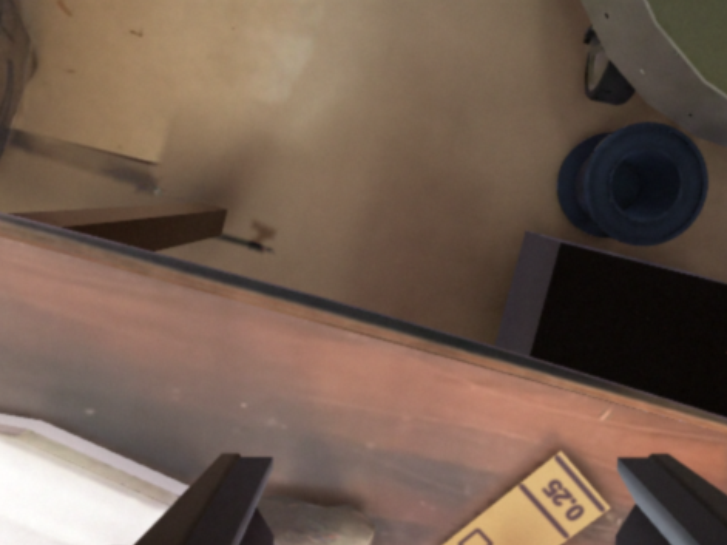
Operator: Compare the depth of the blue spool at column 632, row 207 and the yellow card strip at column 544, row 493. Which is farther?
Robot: The blue spool
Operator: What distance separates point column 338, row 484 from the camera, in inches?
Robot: 11.7 inches
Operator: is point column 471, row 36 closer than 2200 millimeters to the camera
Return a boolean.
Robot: True
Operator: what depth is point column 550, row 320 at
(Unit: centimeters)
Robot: 80.3 centimeters
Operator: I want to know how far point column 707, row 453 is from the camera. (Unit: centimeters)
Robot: 28.5 centimeters
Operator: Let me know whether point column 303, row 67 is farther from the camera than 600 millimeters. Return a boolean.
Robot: True
